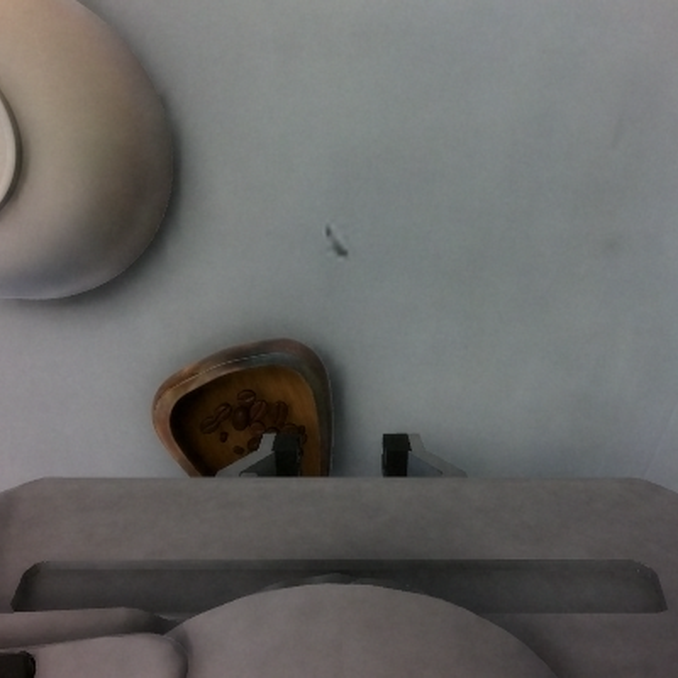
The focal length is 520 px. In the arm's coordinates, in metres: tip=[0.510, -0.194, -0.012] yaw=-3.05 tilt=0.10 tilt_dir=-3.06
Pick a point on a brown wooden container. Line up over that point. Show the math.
Brown wooden container: at (292, 383)
Spot straight below the gripper: (333, 406)
Offset right in the picture ≈ -0.020 m
Offset up in the picture ≈ 0.015 m
Picture right, in the arm's axes = (cos(yaw), sin(yaw)) = (cos(-3.05), sin(-3.05)) = (-0.996, -0.091)
Picture up, in the arm's axes = (-sin(yaw), cos(yaw)) = (0.091, -0.996)
Move = offset right · picture right + offset up · picture up = -0.020 · (-0.996, -0.091) + 0.015 · (0.091, -0.996) = (0.021, -0.013) m
New position = tip + move = (0.510, -0.194) + (0.021, -0.013) = (0.531, -0.207) m
Distance to move = √(0.021² + (-0.013)²) = 0.025 m
Lined up before the move (within 0.02 m)? 0.025 ≥ 0.02, so no
